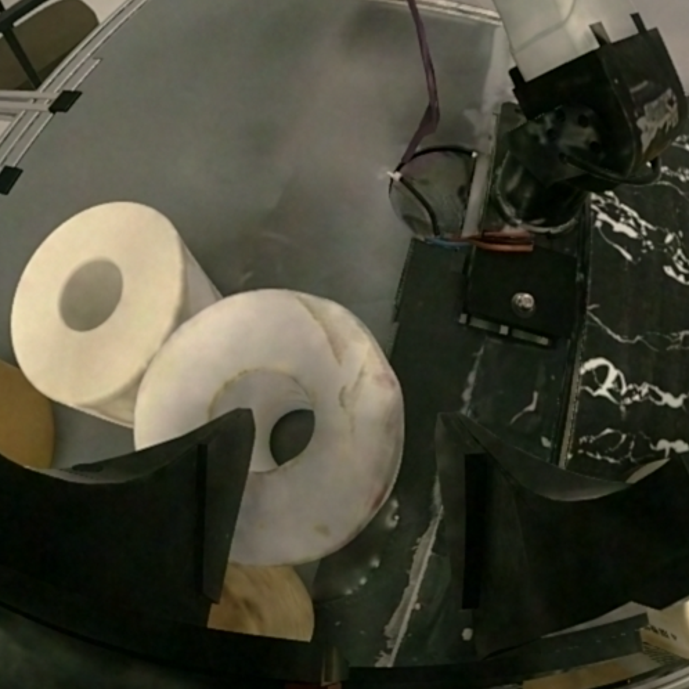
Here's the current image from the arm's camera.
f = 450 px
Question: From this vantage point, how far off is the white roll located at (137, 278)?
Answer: 18.8 cm, roughly.

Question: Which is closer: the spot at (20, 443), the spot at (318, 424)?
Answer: The spot at (318, 424), I think.

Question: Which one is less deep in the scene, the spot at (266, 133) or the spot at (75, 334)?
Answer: It looks like the spot at (75, 334) is nearer.

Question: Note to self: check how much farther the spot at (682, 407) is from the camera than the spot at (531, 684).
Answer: Roughly 7.7 cm farther from the camera.

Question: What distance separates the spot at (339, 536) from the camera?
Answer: 15.3 cm from the camera.

